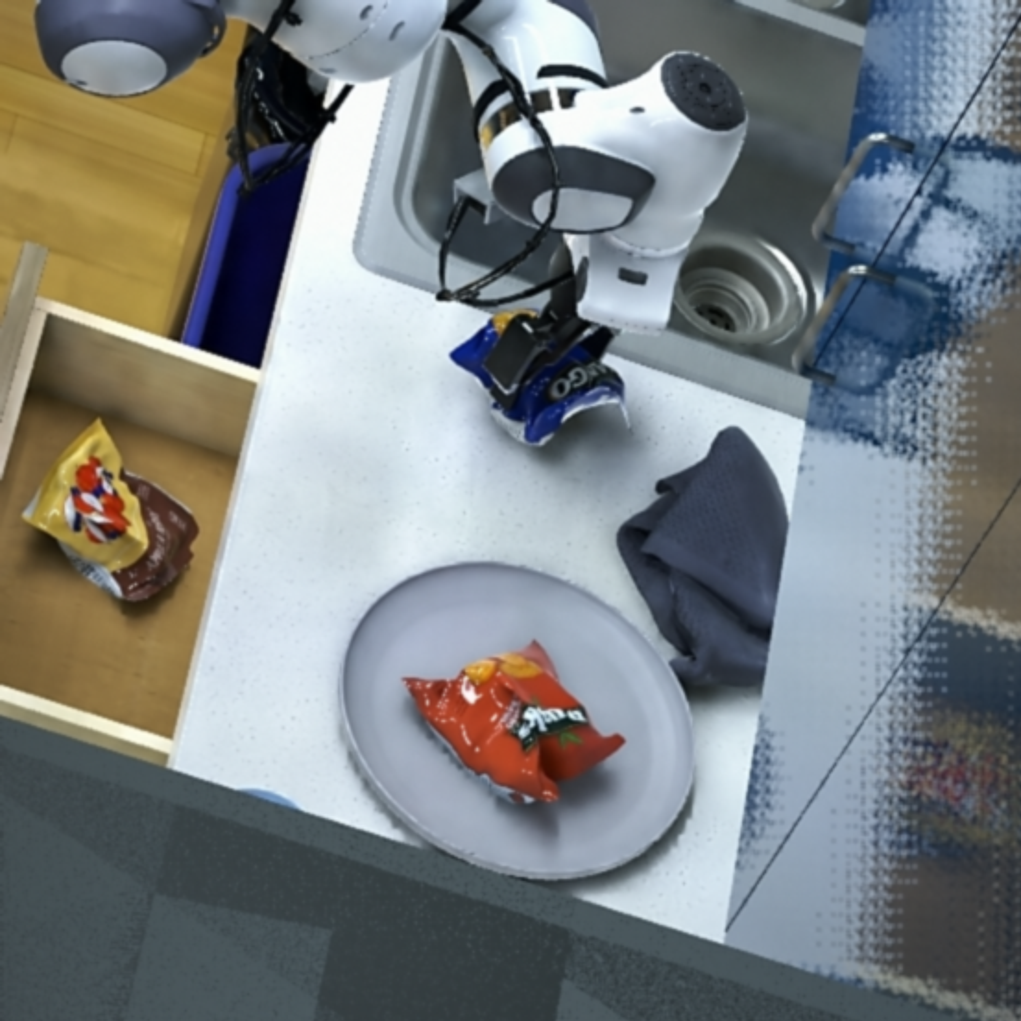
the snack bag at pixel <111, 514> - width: 0.4 feet
